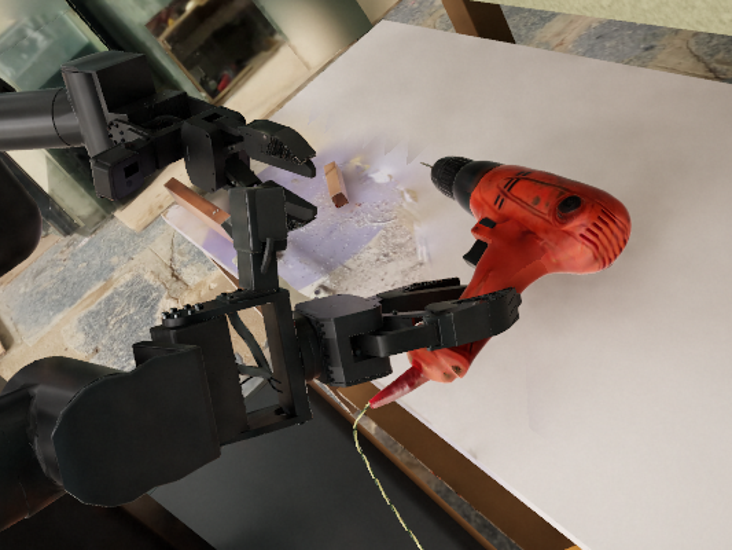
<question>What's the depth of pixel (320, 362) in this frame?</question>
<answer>Pixel (320, 362) lies at roughly 614 mm from the camera.</answer>
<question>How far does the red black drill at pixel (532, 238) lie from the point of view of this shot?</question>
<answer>From the viewpoint of this photo, the red black drill at pixel (532, 238) is 682 mm away.</answer>
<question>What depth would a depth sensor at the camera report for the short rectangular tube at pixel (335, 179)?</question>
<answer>The camera is separated from the short rectangular tube at pixel (335, 179) by 1032 mm.</answer>
